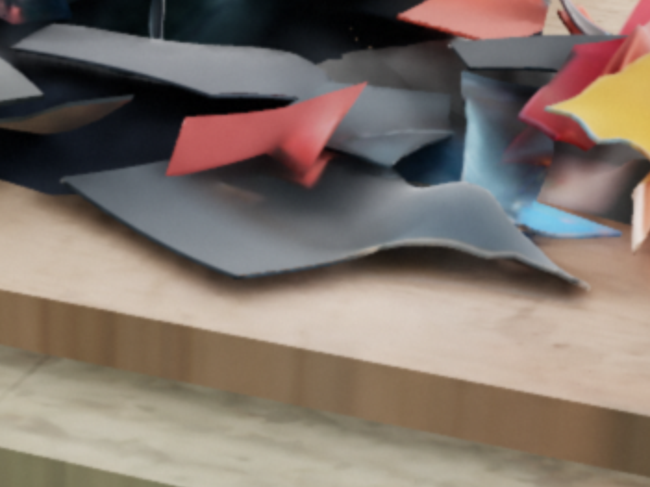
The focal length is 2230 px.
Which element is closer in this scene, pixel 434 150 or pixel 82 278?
pixel 82 278

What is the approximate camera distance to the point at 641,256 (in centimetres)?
65.5

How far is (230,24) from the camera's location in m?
0.80

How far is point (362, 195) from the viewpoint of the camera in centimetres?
67.7

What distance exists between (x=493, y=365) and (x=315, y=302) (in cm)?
5.8

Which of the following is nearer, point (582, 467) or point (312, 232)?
point (582, 467)

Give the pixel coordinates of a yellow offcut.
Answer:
(634, 110)

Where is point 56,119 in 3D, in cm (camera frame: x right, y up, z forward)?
(-8.1, 3.8, 67.3)

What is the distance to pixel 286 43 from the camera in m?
0.79

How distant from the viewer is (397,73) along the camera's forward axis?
0.77 m

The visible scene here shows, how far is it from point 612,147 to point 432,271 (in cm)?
12.0

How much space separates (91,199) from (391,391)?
0.13m

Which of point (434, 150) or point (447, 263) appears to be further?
point (434, 150)

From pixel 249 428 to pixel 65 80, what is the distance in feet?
0.61

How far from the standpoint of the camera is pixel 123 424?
1.901ft

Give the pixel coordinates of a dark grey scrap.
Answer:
(256,208)

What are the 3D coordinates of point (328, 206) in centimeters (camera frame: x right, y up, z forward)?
(0.1, 1.1, 67.5)

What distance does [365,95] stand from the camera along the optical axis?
2.402 ft

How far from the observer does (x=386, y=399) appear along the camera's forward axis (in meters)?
0.58
